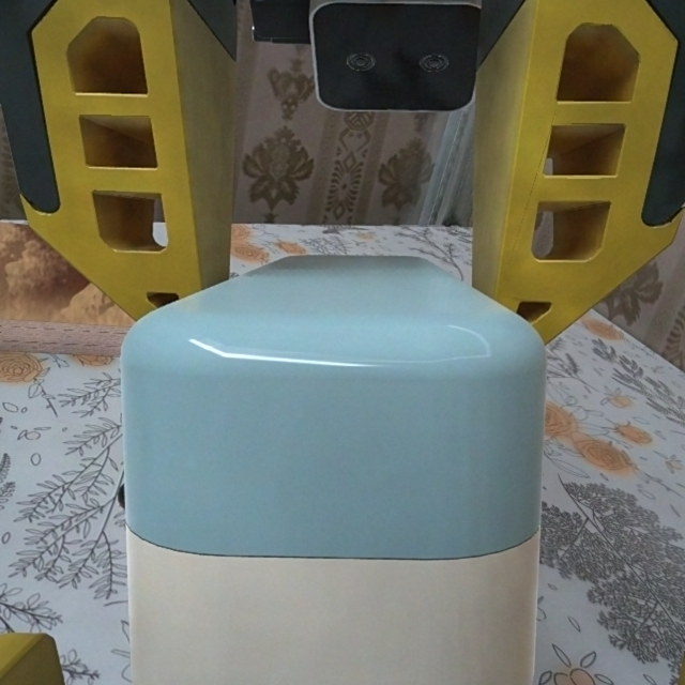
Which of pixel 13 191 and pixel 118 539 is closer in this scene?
pixel 118 539

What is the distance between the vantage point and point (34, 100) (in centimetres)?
11.2

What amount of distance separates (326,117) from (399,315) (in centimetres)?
67.6

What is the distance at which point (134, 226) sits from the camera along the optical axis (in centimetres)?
14.0

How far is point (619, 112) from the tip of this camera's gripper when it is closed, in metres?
0.080

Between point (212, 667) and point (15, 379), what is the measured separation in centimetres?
34.9

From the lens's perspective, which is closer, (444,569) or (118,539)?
(444,569)

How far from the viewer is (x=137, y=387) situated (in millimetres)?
74

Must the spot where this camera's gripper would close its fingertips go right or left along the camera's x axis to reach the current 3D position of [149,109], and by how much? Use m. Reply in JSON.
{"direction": "left", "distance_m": 0.029}

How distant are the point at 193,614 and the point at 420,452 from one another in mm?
25

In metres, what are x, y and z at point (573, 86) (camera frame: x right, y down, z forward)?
(0.038, -0.043, 0.135)

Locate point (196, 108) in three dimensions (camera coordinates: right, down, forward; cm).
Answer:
(-2.2, -3.5, 12.1)

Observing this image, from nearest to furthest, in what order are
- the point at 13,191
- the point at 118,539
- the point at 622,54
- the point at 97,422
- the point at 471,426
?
the point at 471,426 → the point at 622,54 → the point at 118,539 → the point at 97,422 → the point at 13,191

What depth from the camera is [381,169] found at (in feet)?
2.542

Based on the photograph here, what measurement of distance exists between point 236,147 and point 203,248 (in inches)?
23.31

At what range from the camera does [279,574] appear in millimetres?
72

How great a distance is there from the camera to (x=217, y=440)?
2.77 inches

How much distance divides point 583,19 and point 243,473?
75 mm

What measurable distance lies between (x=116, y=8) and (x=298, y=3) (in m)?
0.102

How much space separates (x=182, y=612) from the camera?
7.4 centimetres

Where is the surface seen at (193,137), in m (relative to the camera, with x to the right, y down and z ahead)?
(-0.022, -0.030, 0.119)

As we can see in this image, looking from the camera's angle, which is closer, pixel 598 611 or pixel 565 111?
pixel 565 111

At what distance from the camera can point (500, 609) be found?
0.074 meters

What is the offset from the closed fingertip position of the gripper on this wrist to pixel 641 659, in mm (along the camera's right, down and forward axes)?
(114, 87, 225)

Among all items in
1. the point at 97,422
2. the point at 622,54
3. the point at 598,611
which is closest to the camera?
the point at 622,54

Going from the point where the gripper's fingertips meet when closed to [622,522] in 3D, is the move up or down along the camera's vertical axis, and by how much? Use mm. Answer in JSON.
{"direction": "down", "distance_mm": 50}

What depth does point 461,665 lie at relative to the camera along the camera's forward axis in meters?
0.073
